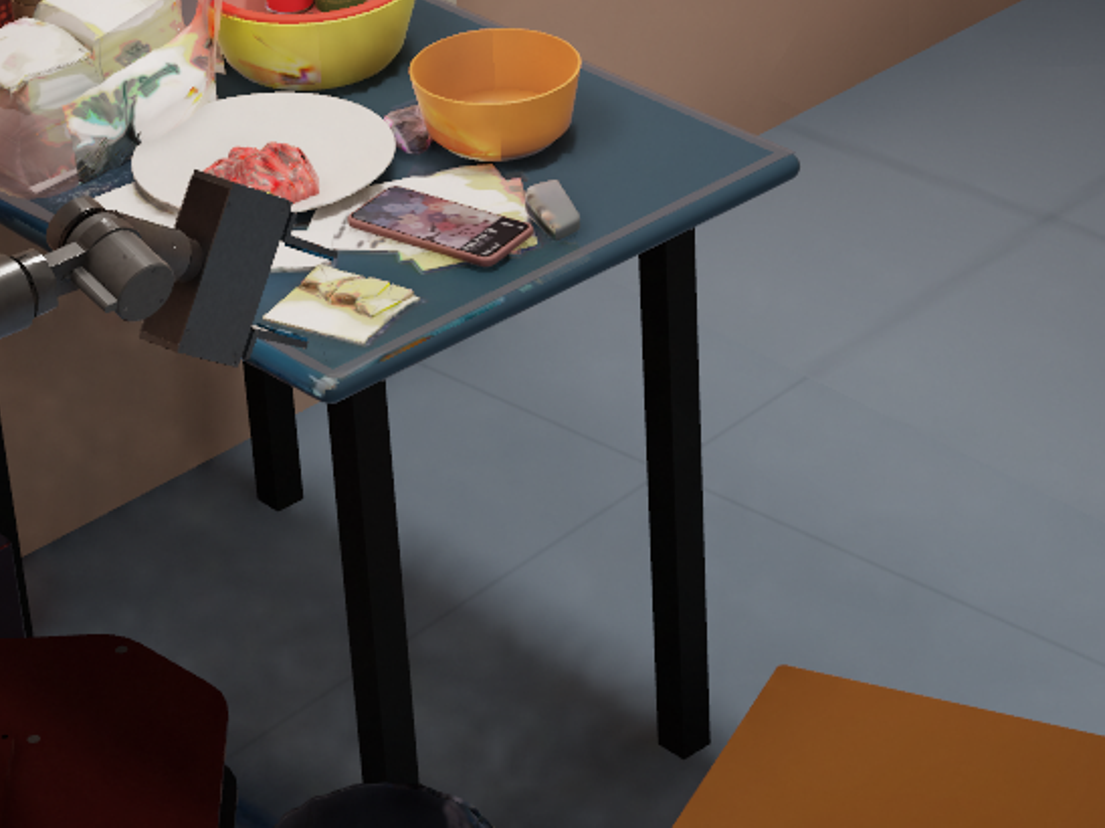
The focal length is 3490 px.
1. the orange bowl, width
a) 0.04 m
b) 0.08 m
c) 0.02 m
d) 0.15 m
d) 0.15 m
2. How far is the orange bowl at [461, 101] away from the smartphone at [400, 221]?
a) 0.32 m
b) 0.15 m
b) 0.15 m
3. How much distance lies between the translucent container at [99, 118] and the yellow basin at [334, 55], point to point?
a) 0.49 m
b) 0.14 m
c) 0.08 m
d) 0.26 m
d) 0.26 m
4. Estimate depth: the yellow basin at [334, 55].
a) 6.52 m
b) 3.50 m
b) 3.50 m
